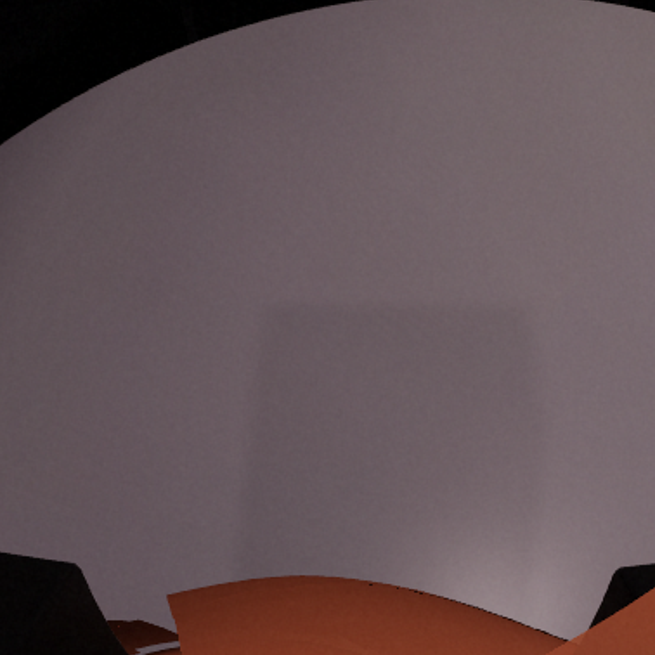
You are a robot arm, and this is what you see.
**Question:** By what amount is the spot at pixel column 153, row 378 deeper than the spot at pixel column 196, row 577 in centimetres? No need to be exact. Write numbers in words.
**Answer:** Five centimetres

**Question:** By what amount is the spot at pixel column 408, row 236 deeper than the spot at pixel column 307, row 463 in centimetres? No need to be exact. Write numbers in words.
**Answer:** Six centimetres

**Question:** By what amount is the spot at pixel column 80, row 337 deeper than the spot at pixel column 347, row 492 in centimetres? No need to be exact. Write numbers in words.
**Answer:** Four centimetres

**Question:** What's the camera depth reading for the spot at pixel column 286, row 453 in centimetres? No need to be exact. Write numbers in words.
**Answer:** Twenty-two centimetres

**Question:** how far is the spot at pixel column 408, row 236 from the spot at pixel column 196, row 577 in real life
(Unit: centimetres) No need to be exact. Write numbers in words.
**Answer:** Sixteen centimetres

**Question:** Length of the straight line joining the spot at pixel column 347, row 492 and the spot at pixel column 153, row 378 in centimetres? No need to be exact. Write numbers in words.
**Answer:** Nine centimetres

